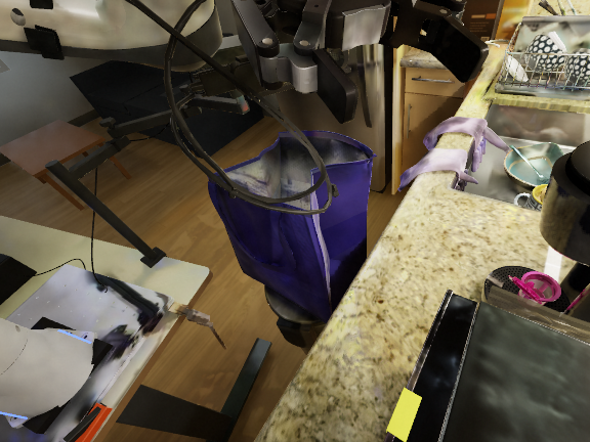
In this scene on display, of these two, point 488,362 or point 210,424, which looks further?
point 210,424

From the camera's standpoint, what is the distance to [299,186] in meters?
0.840

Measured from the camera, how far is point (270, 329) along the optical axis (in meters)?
1.457

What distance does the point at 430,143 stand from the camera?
34.45 inches

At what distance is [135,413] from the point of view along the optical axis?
770 mm

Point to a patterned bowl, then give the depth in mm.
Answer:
[578, 69], 715 mm

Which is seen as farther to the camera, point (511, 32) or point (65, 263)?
point (511, 32)

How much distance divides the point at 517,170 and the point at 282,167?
74.9 centimetres

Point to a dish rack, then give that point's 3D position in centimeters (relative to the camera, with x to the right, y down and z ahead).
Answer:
(585, 93), at (92.9, -40.9, 76.2)

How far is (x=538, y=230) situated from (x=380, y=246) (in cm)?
32.8

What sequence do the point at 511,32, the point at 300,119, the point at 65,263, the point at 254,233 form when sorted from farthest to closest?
1. the point at 300,119
2. the point at 511,32
3. the point at 65,263
4. the point at 254,233

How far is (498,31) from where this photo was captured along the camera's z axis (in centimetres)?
113.5

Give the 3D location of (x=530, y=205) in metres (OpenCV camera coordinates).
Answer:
(0.623, -0.042, 0.651)

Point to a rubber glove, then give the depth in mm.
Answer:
(473, 126), 779 mm

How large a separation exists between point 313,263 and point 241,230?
0.207m

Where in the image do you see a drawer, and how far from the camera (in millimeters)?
(423, 85), 1312 millimeters

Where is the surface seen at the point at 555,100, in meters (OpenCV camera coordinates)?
(0.840, -0.389, 0.781)

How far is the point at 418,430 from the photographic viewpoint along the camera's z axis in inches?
6.10

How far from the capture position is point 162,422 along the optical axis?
2.789 feet

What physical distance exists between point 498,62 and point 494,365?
1.350 metres

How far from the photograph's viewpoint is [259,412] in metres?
1.219
